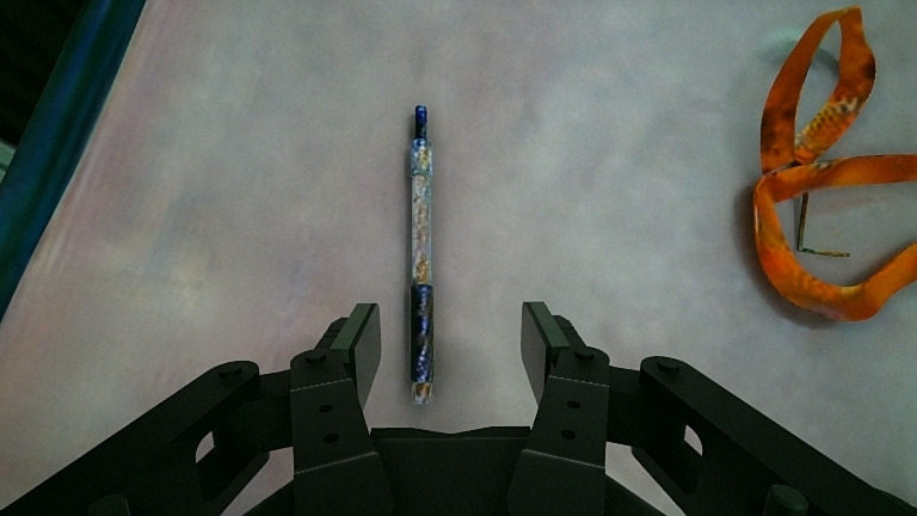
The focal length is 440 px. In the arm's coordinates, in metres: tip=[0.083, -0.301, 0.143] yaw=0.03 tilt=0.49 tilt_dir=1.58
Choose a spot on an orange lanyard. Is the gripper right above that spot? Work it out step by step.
Orange lanyard: at (824, 203)
Where the gripper would land: (450, 339)
Gap right in the picture ≈ 0.186 m
Gap up in the picture ≈ 0.063 m
Picture right, in the arm's axes = (cos(yaw), sin(yaw)) = (cos(0.03), sin(0.03)) = (1.000, 0.030)
Picture up, in the arm's axes = (-sin(yaw), cos(yaw)) = (-0.030, 1.000)
Move = gap right × picture right + gap up × picture up = 0.186 × (1.000, 0.030) + 0.063 × (-0.030, 1.000) = (0.184, 0.069) m
New position = tip + move = (0.083, -0.301) + (0.184, 0.069) = (0.267, -0.232) m
Distance to move = √(0.184² + 0.069²) = 0.197 m
Lined up (within 0.02 m)? 0.197 ≥ 0.02, so no
